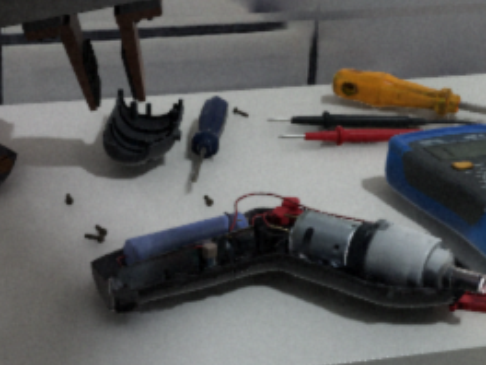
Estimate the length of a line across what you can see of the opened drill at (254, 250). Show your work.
Actual span ≈ 16.5 cm
Edge pixels: (108, 254), (445, 247)
Span in pixels = √((445 - 108)² + (254 - 247)²) = 337 px
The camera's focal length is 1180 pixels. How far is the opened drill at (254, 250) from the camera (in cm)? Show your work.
Depth = focal length · actual span / span in pixels = 1180 · 16.5 / 337 = 57.8 cm
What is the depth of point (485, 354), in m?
0.55
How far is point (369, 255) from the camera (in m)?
0.57
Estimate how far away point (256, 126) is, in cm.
81.7
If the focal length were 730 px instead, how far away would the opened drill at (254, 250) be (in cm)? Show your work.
Depth = focal length · actual span / span in pixels = 730 · 16.5 / 337 = 35.7 cm
